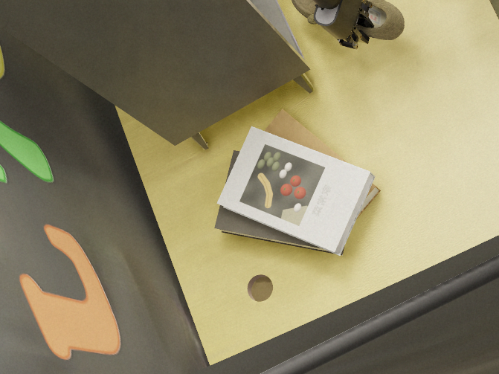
Estimate the camera's range to the dark book near column 228, row 221. No need to be exact.
About 261 cm.
Determine the physical width of the white book near column 290, row 172. No need to be exact.
About 17 cm.
Please estimate how far the dark book near column 228, row 221 lies from the white book near column 290, row 172. No need to be exact.
About 17 cm.
Find the distance between the white book near column 290, row 172 and the camera. No need to be exact.
About 254 cm.
